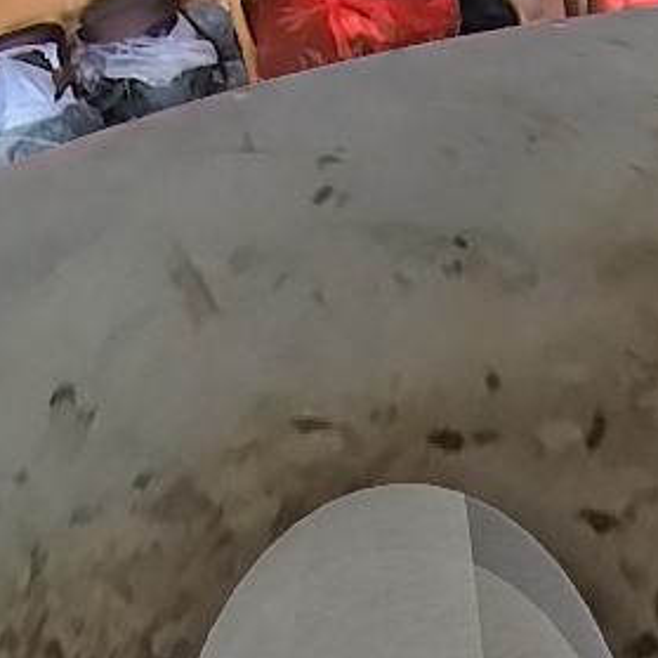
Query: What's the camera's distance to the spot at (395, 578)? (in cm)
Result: About 12 centimeters from the camera.
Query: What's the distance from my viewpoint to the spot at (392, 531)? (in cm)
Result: It's about 13 centimeters away.
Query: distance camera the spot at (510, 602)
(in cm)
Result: About 11 centimeters.
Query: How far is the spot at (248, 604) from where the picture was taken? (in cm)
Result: Somewhere near 12 centimeters.
